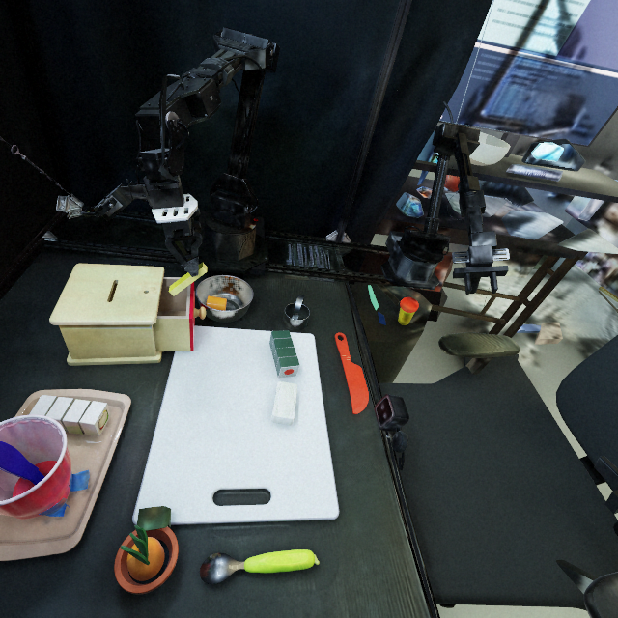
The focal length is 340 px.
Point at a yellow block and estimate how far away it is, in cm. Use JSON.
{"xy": [180, 284], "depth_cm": 58.9}
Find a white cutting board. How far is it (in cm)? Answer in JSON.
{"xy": [199, 416], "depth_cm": 56.2}
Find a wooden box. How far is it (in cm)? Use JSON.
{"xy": [135, 306], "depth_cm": 57.4}
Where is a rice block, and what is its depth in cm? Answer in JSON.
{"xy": [282, 409], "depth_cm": 57.8}
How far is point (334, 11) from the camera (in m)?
0.707
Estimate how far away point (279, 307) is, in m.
0.811
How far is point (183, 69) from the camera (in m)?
0.784
